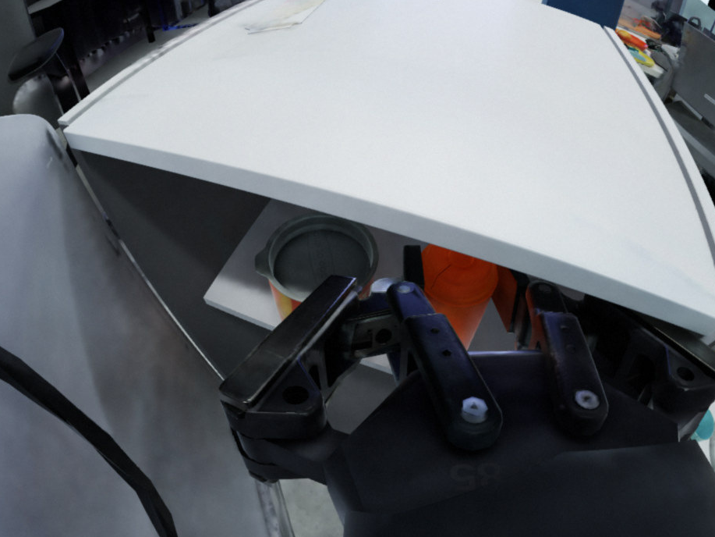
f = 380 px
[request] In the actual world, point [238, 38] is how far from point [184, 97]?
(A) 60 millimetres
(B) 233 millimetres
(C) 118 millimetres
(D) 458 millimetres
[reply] A
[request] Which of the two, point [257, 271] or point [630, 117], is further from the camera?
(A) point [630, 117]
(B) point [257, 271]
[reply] B
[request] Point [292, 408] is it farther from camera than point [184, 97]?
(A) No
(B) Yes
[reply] A
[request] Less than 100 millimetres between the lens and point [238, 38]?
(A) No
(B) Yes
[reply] A
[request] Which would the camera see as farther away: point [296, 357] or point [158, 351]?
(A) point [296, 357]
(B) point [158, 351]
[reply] B
